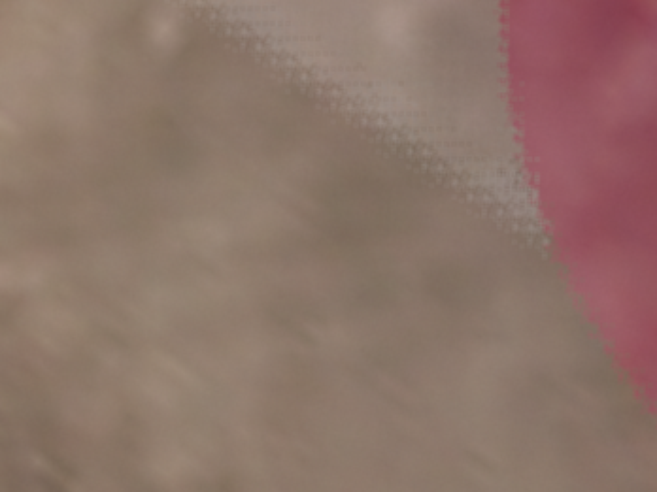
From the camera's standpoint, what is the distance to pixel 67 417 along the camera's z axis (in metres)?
0.130

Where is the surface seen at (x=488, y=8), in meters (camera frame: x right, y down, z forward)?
(0.013, -0.020, 0.131)

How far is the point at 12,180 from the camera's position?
0.135m

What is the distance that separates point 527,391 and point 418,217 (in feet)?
0.055

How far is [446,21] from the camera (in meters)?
0.132

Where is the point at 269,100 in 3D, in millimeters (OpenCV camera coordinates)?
(-5, -12, 133)

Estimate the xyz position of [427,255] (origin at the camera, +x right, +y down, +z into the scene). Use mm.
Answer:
(8, 1, 127)

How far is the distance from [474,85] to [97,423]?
41mm

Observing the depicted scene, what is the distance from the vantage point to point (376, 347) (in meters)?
0.126

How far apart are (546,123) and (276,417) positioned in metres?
0.032

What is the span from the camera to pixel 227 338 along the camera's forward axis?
129 mm

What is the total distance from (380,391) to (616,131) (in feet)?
0.092

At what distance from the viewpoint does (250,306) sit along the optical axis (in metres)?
0.129

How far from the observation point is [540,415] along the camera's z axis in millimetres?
123

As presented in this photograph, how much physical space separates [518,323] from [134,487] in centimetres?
3.3

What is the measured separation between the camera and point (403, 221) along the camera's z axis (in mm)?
128

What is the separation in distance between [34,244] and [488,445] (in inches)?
1.63

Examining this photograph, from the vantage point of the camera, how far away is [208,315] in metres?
0.129
